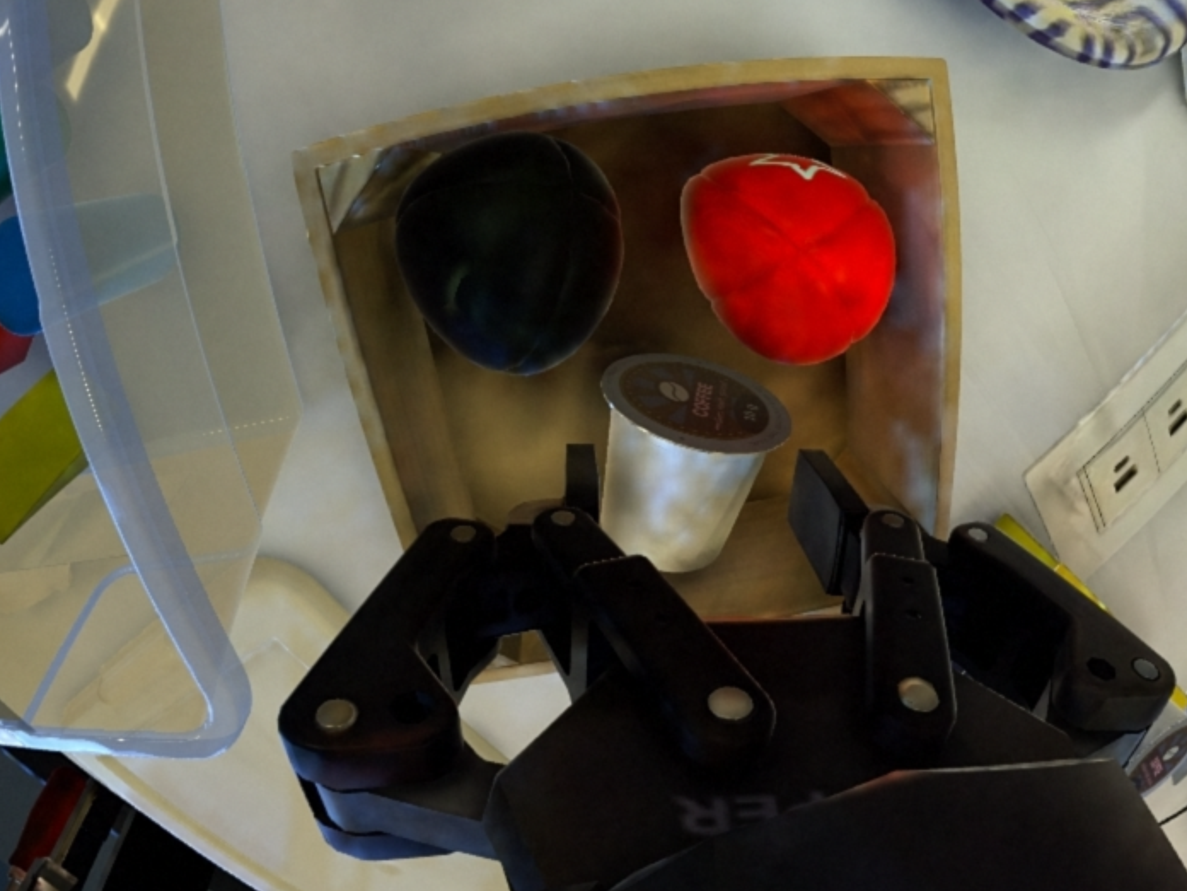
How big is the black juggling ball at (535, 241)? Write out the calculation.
Real span: about 5.0 cm
Endpoints: (414, 302), (617, 200)
Span in pixels = sqrt((617 - 414)^2 + (302 - 200)^2) = 227 px
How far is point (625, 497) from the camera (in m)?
0.171
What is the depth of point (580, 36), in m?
0.151
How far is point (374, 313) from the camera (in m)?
0.136
